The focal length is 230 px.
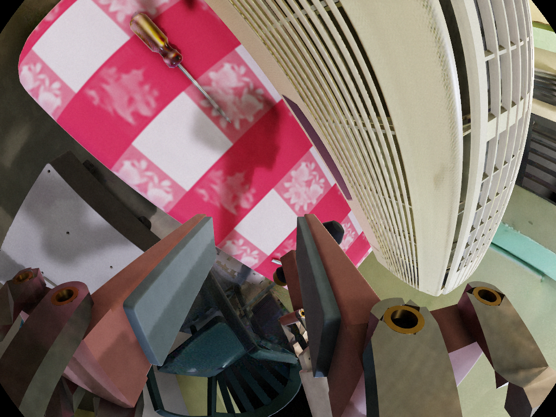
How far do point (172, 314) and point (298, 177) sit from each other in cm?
33.8

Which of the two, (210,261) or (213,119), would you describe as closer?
(210,261)

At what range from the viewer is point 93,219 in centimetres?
51.1

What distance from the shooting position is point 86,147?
0.633ft

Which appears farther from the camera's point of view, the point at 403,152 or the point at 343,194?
the point at 343,194

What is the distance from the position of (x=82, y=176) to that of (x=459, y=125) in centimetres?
86.3

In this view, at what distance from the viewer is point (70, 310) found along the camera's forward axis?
0.071 feet

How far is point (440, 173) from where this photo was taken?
15.0cm

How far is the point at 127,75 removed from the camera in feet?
0.608

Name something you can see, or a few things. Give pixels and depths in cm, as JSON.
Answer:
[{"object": "yellow handled screwdriver", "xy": [153, 36], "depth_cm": 16.6}, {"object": "dark teal plastic chair", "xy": [212, 340], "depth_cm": 87.5}]

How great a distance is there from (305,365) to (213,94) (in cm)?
31.4

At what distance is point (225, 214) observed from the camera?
330 millimetres

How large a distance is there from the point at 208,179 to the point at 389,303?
11.54 inches

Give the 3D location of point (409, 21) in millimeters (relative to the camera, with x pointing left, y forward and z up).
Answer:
(-67, 73, 95)

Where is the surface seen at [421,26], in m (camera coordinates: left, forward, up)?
(-0.073, 0.071, 0.092)

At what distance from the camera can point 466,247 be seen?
0.229 metres

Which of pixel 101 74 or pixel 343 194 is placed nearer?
pixel 101 74

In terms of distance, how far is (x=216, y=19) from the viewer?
0.204 m
